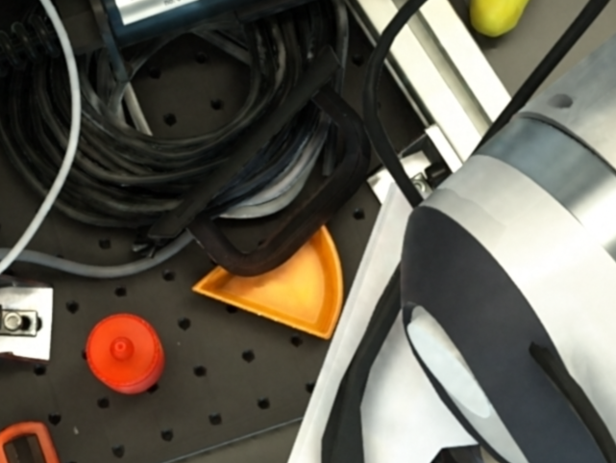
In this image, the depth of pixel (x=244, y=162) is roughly 109.6 centimetres.
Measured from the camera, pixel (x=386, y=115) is 116.6 centimetres away.
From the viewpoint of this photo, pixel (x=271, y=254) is 112.4 centimetres away.
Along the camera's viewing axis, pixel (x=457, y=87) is 114.3 centimetres out.
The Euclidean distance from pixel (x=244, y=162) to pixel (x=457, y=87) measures 12.2 centimetres.
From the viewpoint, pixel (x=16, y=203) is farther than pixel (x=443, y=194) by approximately 43.0 centimetres.
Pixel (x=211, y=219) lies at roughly 115.2 centimetres from the camera.
